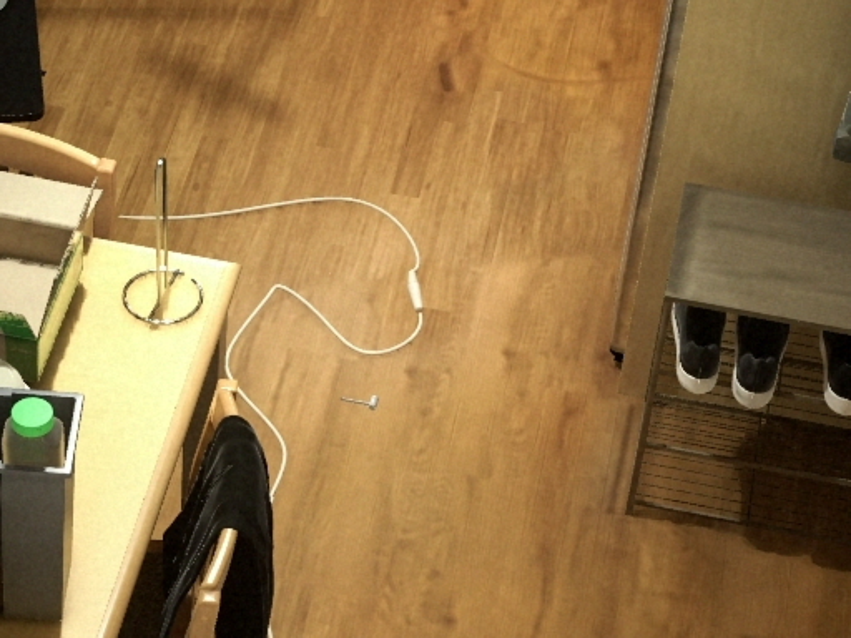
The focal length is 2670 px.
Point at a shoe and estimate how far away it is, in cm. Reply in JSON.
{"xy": [760, 339], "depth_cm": 493.6}
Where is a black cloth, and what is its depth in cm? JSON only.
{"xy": [221, 497], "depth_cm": 404.6}
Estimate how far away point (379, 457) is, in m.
5.319
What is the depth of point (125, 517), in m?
4.133
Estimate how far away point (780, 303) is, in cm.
484.9
